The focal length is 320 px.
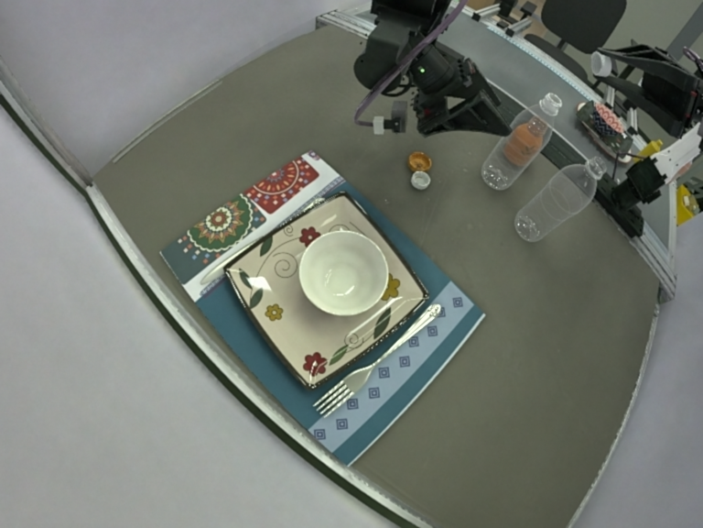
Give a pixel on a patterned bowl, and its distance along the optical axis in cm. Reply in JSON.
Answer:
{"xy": [608, 127], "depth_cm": 58.9}

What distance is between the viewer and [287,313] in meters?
0.417

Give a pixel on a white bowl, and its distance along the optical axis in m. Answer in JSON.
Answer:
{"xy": [335, 260], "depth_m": 0.434}

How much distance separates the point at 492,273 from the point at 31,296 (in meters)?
0.568

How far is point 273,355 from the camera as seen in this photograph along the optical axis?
40.2 cm

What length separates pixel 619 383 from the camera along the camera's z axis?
432 millimetres

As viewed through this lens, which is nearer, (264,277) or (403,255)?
(264,277)

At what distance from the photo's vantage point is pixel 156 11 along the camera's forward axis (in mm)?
378

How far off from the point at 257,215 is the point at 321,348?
22.2 cm

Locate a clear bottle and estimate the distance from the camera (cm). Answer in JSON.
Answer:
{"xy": [521, 148], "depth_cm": 42.9}

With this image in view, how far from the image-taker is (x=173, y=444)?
0.181m

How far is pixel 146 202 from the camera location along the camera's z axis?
0.464m

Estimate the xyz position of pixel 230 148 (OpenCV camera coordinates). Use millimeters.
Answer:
(-218, -206, 515)

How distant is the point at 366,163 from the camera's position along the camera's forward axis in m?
0.529

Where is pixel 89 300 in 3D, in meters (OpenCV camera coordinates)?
(-0.262, 0.036, 0.240)

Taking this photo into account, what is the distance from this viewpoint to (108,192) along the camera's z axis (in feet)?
1.519

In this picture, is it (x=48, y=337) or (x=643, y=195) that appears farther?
(x=643, y=195)

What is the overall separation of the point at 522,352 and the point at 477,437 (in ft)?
0.496

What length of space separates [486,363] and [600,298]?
1.013ft

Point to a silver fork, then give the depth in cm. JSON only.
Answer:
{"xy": [357, 384], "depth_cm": 39.7}

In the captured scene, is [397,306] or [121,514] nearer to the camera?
[121,514]
